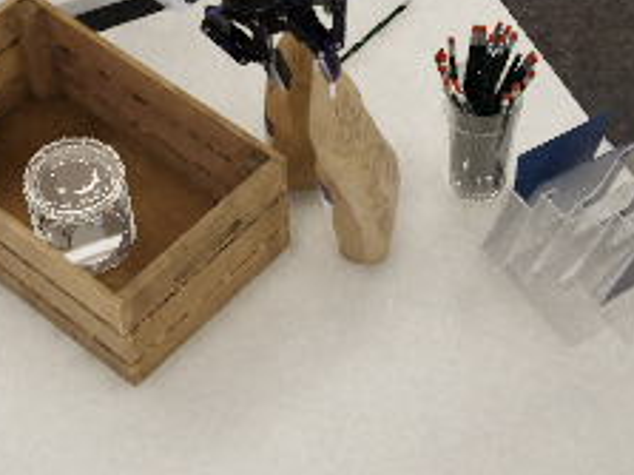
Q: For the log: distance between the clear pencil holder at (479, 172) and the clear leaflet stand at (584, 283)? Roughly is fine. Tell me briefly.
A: roughly 0.2 m
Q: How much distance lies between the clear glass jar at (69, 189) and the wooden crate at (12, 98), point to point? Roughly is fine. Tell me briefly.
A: Approximately 0.2 m.
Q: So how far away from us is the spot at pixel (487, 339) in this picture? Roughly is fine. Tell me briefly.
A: It's 1.5 m away.
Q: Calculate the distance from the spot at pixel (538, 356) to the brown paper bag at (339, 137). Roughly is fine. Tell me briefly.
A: Looks like 0.3 m.
